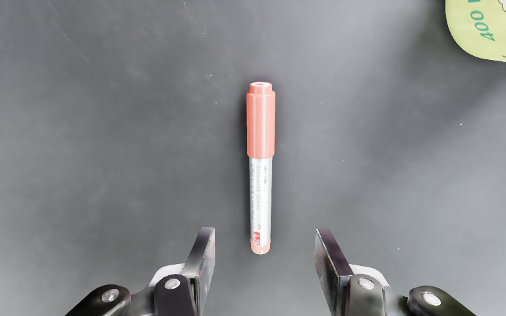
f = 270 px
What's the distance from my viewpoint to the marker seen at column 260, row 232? 8.5 inches
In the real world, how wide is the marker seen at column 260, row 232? 0.6 inches
